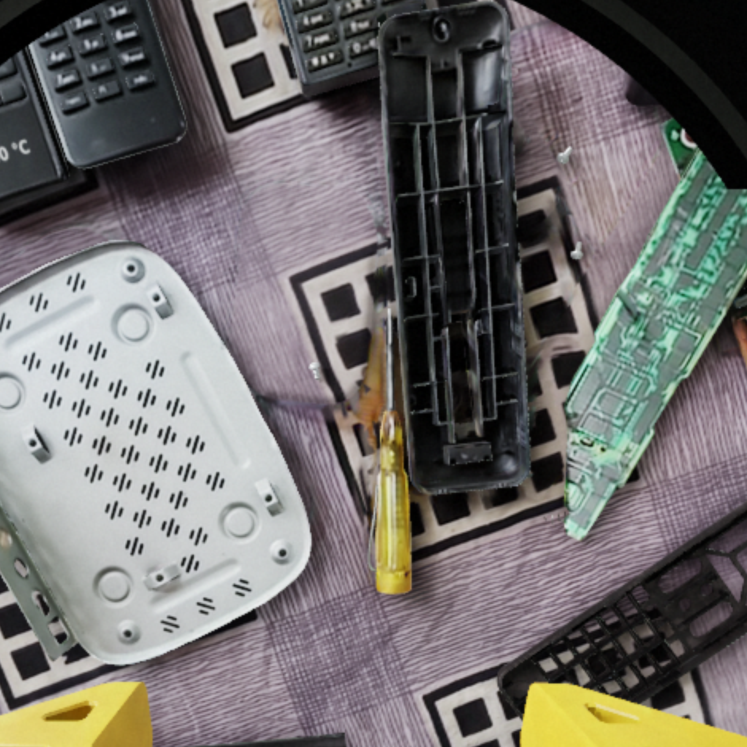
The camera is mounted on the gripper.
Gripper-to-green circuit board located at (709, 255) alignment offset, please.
16.1 cm right, 3.3 cm up
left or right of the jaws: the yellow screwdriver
Right
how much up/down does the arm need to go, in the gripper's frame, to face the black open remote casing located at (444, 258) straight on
3.2 cm up
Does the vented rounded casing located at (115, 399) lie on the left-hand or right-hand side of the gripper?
Left
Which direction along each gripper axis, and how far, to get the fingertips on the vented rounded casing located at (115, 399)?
8.9 cm left, 2.6 cm down, 20.4 cm forward
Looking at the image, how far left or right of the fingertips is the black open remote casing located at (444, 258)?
5.0 cm right
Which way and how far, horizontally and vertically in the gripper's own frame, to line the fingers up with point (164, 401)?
6.7 cm left, 2.7 cm down
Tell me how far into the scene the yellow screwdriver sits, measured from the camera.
Approx. 29.3 cm
